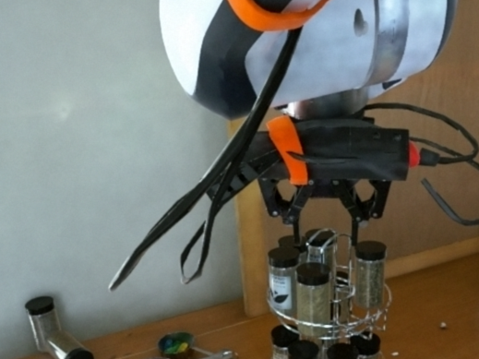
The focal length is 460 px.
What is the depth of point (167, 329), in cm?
86.6
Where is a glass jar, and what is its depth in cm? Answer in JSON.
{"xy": [316, 308], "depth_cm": 57.6}
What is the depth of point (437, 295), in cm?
97.1
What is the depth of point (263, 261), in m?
0.872
